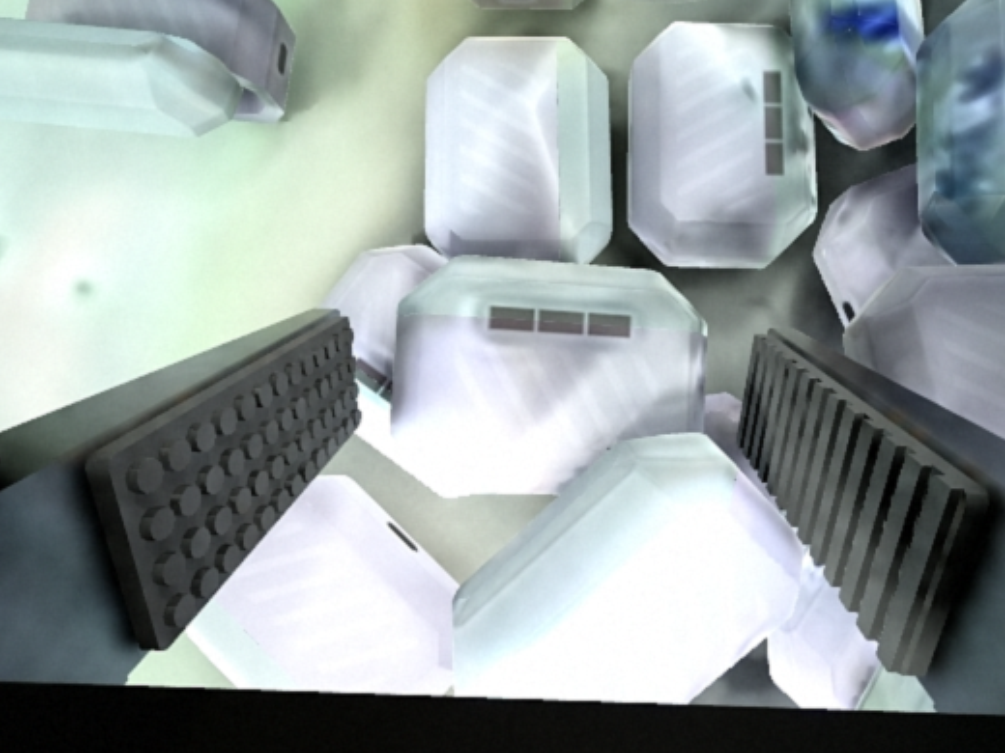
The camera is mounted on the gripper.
- the case at pixel (714, 143)_width: 0.043 metres
- the white case at pixel (617, 367) to the case at pixel (714, 143) straight line: 0.062 metres
- depth reading for the case at pixel (714, 143): 0.120 metres
